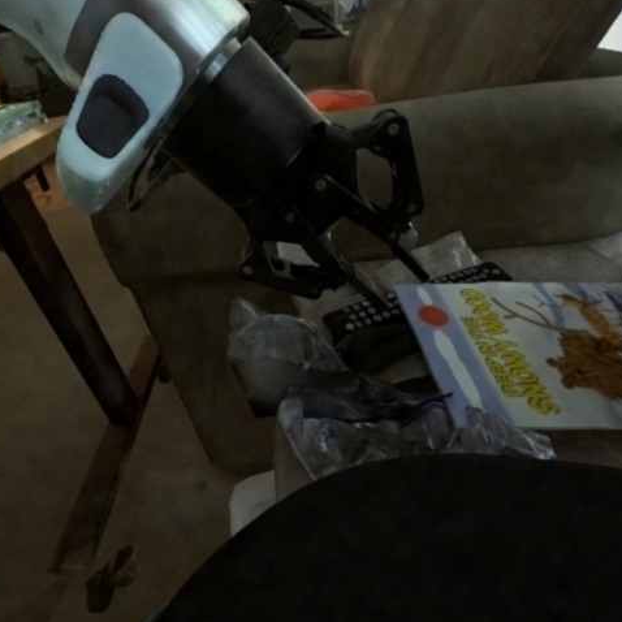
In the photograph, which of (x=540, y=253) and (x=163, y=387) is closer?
(x=540, y=253)

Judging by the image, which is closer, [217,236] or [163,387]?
[217,236]

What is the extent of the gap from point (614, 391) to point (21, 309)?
2027 mm

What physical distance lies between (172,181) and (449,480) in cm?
47.8

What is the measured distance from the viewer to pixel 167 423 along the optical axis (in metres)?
1.113

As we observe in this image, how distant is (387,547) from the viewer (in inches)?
4.20

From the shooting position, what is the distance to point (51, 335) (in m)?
1.471

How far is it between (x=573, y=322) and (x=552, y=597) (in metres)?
0.326

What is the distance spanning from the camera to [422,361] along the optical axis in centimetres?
31.9

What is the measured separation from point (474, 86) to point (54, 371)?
1.478 metres

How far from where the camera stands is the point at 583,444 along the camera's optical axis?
30.7 centimetres

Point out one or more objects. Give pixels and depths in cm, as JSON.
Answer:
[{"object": "book", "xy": [543, 344], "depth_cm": 33.9}]

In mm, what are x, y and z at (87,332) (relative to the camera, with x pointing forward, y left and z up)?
(713, 439, -39)

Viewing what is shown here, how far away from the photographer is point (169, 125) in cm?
18.7

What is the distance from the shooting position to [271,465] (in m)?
0.927

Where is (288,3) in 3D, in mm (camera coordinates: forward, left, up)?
(279, 20, 226)

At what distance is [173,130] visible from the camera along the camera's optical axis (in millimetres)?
183

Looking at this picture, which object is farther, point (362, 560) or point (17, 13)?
point (17, 13)
